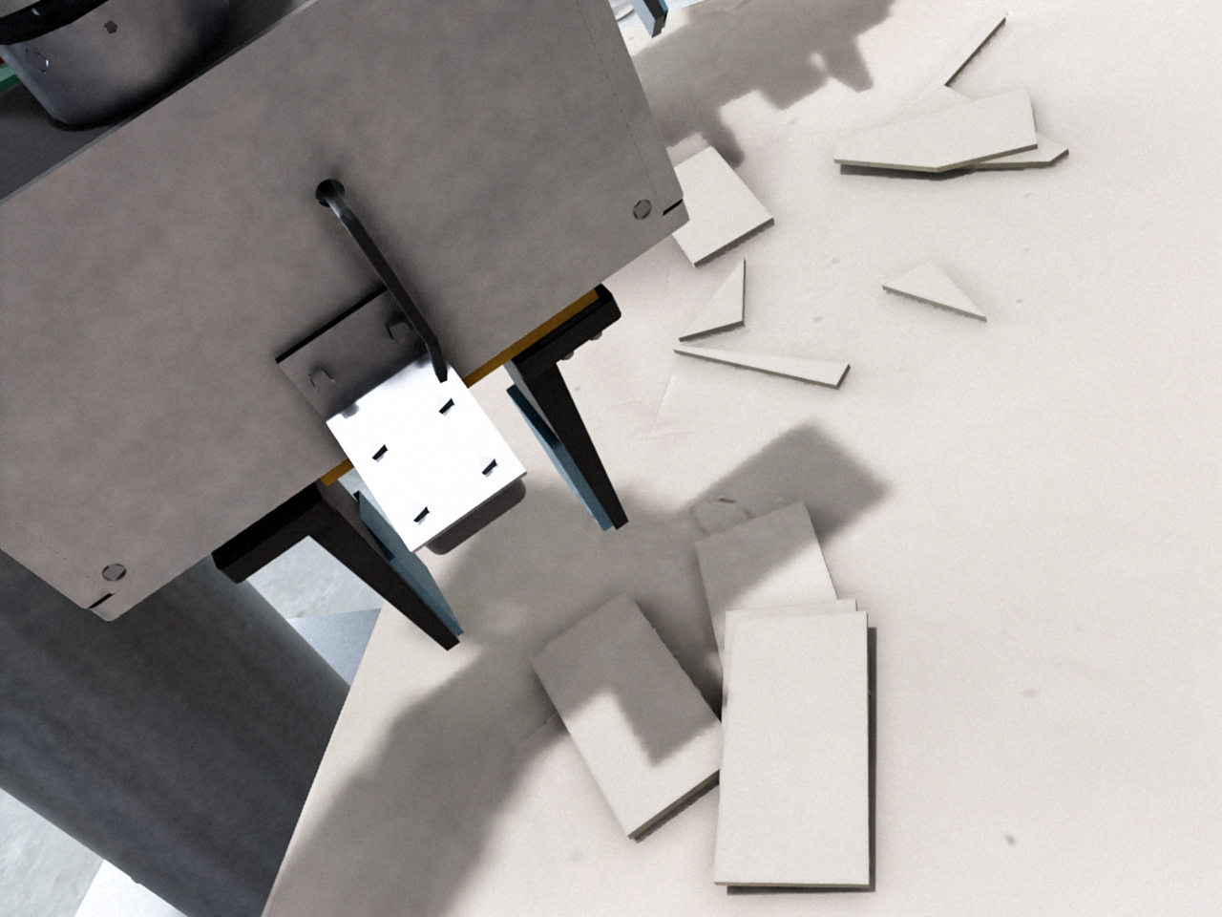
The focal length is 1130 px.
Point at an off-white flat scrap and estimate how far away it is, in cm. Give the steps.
Pixel: (969, 140)
Edge pixels: (857, 165), (1032, 117)
Span in the image = √((1032 − 857)² + (165 − 117)²) = 181 px
Physical span ≈ 6.4 cm
Depth = focal length × physical span / span in the image = 1130 × 6.4 / 181 = 40.0 cm
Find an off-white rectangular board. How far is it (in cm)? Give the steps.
Pixel: (796, 691)
Edge pixels: (723, 749), (868, 749)
Span in the image = 868 − 723 = 145 px
Physical span ≈ 3.6 cm
Depth = focal length × physical span / span in the image = 1130 × 3.6 / 145 = 28.1 cm
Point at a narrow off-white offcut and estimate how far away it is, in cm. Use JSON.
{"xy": [986, 31], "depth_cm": 46.2}
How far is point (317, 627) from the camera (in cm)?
103.0
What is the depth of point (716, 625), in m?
0.323
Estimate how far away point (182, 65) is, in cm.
18.4
